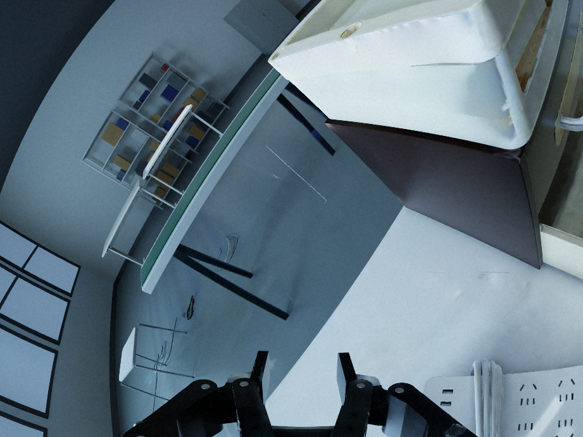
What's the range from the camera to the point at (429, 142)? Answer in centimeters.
Around 22.0 centimetres

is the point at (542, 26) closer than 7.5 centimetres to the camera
Nope

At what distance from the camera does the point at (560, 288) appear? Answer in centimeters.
Around 23.8 centimetres

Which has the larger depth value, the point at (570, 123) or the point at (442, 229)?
The point at (442, 229)

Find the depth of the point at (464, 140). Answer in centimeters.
Around 19.0 centimetres

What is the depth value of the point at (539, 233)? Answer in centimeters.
Around 21.8 centimetres

